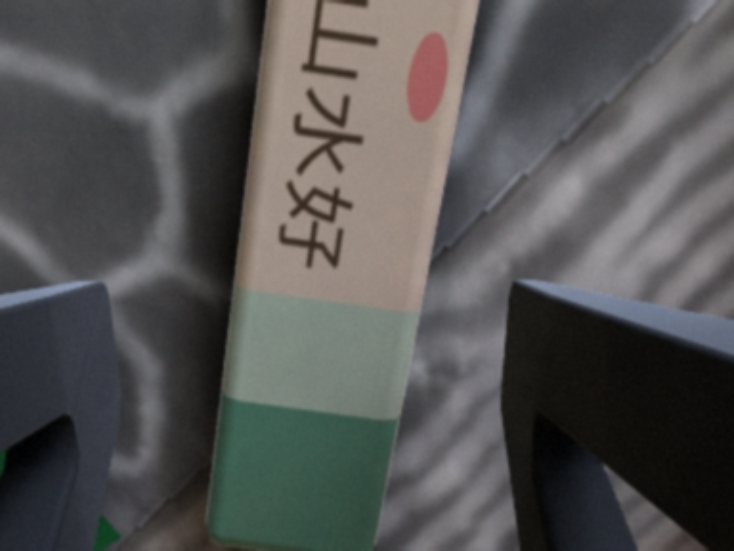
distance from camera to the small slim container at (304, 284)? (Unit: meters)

0.097 meters

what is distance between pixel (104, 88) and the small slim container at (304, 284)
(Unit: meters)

0.031 meters

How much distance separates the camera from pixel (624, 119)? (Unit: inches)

4.1 inches

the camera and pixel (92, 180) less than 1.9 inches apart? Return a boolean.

false

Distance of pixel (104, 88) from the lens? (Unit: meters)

0.101 meters

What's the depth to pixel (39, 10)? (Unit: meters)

0.098 meters

